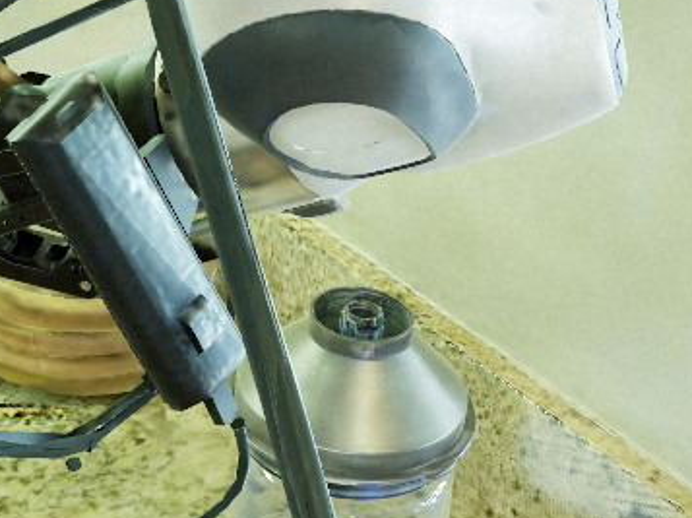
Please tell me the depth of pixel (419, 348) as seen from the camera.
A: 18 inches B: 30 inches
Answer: B
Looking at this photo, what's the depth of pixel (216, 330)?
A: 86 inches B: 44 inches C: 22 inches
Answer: C
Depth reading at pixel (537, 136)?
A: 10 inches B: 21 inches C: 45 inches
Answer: B
